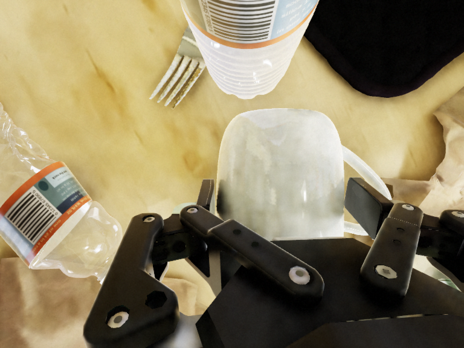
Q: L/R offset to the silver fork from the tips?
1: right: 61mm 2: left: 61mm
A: 2
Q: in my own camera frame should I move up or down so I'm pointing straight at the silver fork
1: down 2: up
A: 2
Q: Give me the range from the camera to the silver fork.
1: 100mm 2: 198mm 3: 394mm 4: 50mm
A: 2
